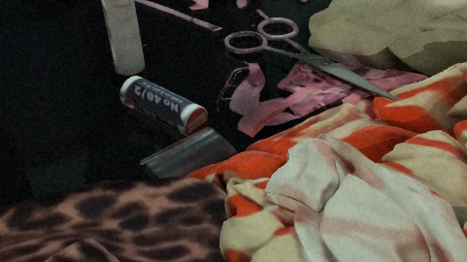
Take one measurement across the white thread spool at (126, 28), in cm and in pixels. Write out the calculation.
Real size ≈ 2.0 cm
Opposite edges: (107, 32), (138, 26)
Size in pixels = √((138 − 107)² + (32 − 26)²) = 32 px
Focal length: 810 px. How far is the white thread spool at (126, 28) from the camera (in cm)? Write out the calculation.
Distance = focal length × real size ÷ size in pixels = 810 × 2.0 ÷ 32 = 50.6 cm
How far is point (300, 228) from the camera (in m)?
0.354
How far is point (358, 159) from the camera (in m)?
0.392
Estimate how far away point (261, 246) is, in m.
0.354
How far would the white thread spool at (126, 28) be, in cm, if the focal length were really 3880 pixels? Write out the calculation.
Distance = focal length × real size ÷ size in pixels = 3880 × 2.0 ÷ 32 = 242.5 cm
